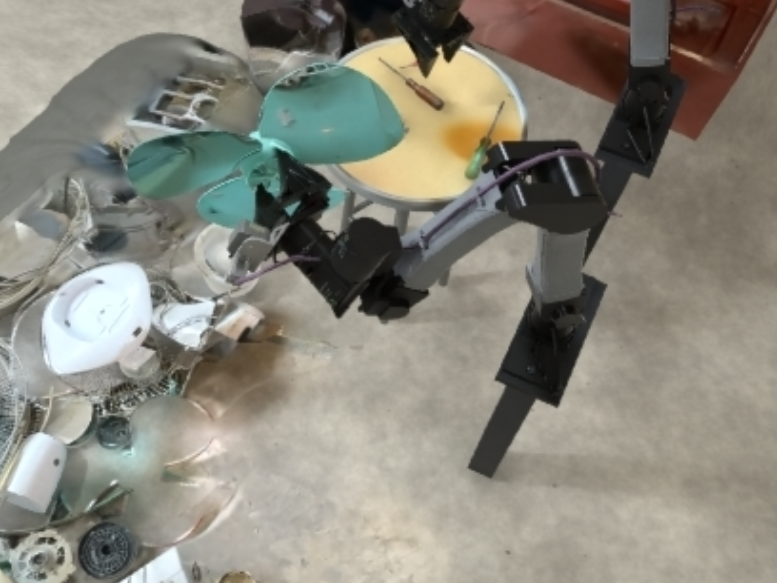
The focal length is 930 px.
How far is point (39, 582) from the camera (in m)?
1.798
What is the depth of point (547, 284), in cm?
123.4
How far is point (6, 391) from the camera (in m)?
2.013
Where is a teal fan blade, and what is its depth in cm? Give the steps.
Location: (324, 103)
Edges: (159, 199), (386, 93)
Span in the image = sqrt((386 - 159)^2 + (199 - 93)^2) = 251 px
Actual span ≈ 33.1 cm
Distance = focal length * actual span / span in the image = 930 * 33.1 / 251 = 122.6 cm
